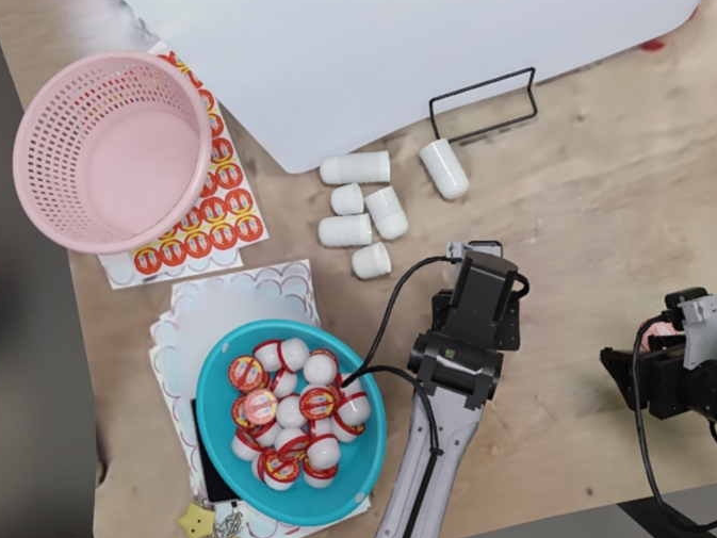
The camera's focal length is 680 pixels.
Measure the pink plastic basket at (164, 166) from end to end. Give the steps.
Physical size ≈ 30.4 cm
Opposite edges: (37, 227), (187, 77)
Size in the image = √((187 − 37)² + (227 − 77)²) = 212 px
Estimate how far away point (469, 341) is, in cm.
69.2
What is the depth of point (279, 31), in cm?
67.1
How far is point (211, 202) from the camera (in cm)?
107.3
